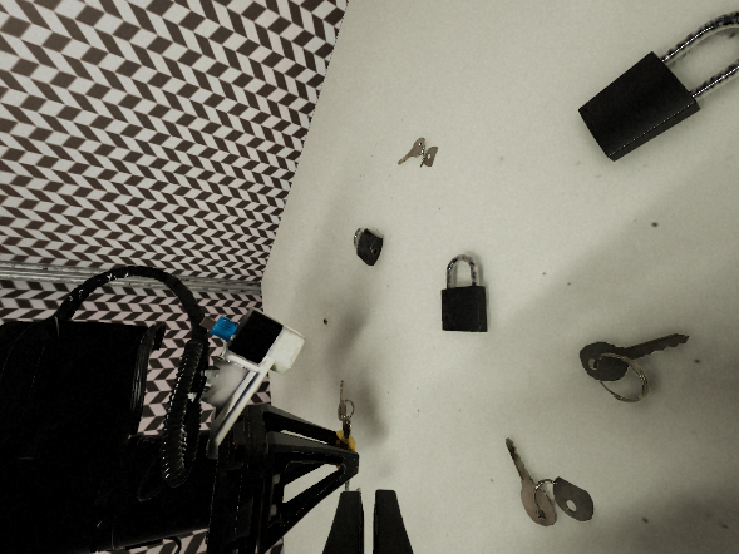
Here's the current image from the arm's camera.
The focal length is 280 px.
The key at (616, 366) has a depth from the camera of 0.123 metres.
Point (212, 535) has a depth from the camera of 0.154 metres.
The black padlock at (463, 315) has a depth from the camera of 0.181 metres.
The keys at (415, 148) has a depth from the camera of 0.255 metres.
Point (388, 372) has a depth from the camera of 0.266 metres.
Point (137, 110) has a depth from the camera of 0.491 metres.
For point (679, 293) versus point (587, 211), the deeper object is point (587, 211).
